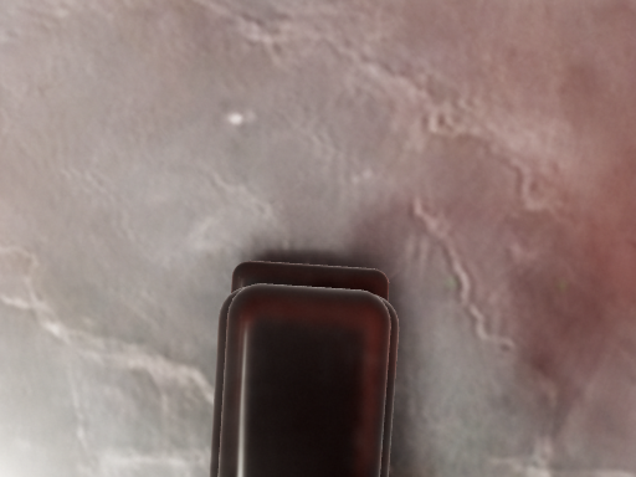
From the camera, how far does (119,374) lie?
11.8cm

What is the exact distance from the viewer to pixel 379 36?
0.116m

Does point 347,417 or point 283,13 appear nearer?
point 347,417

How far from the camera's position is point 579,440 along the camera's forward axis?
12.0 cm

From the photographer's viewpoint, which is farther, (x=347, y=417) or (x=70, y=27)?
(x=70, y=27)

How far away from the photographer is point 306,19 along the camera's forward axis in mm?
115

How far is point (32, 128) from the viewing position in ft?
0.379

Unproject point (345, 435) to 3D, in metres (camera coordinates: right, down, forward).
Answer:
(0.004, 0.027, 0.082)

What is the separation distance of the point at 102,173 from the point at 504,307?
0.271ft

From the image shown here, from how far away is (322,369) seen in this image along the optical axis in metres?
0.081

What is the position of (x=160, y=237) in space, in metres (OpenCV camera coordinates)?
(-0.031, 0.000, 0.117)

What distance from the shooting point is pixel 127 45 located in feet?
0.378

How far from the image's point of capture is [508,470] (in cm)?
12.0

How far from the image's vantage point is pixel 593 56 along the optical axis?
0.116 metres

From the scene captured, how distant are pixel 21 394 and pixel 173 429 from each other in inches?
1.20

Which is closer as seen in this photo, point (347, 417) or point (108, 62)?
point (347, 417)

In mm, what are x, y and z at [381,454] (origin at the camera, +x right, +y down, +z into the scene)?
(9, 31, 86)

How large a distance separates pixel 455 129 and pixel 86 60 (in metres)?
0.072

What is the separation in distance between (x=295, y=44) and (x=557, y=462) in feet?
0.319

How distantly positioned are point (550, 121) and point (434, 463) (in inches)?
2.81

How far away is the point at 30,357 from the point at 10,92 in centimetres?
5.1
